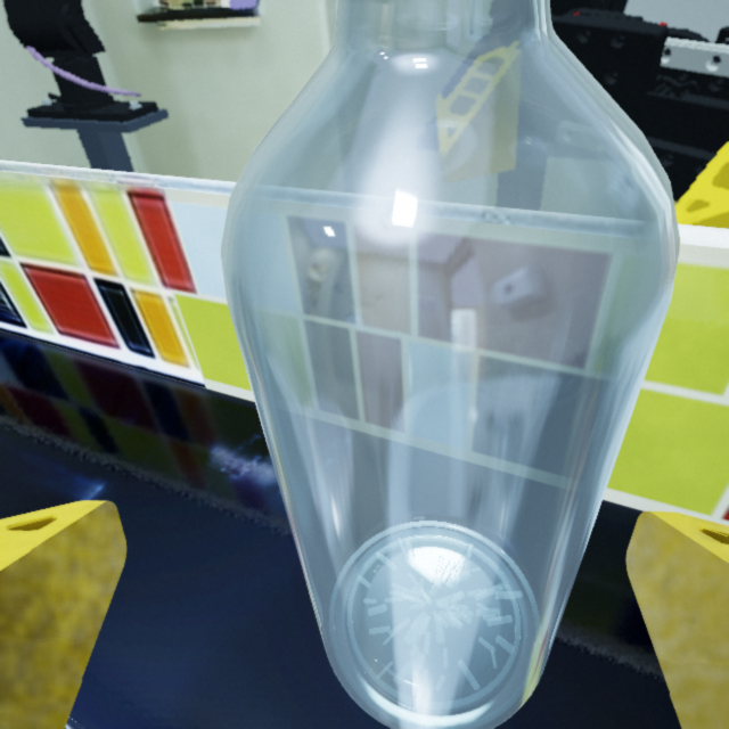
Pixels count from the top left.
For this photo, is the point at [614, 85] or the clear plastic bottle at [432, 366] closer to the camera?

clear plastic bottle at [432, 366]

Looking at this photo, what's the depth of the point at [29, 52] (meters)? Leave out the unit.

0.166

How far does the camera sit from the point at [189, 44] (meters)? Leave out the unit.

0.141

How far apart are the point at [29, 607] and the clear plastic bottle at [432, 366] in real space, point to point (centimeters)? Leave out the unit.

6.6

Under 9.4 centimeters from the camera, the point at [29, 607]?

Yes.

